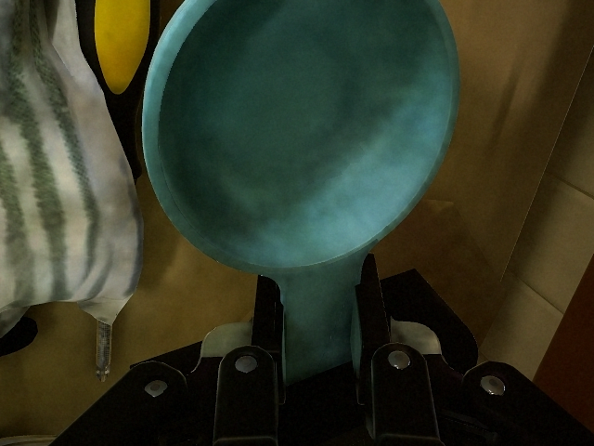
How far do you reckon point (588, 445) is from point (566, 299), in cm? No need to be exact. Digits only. 31
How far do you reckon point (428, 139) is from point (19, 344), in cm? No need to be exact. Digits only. 18
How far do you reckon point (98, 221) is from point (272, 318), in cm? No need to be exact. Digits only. 8
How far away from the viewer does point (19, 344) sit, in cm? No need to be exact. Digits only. 21
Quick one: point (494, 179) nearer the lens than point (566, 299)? Yes.
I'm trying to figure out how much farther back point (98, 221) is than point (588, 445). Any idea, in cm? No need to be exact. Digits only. 8
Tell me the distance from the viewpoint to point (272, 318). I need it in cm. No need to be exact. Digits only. 13
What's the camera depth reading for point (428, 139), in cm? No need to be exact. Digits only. 13
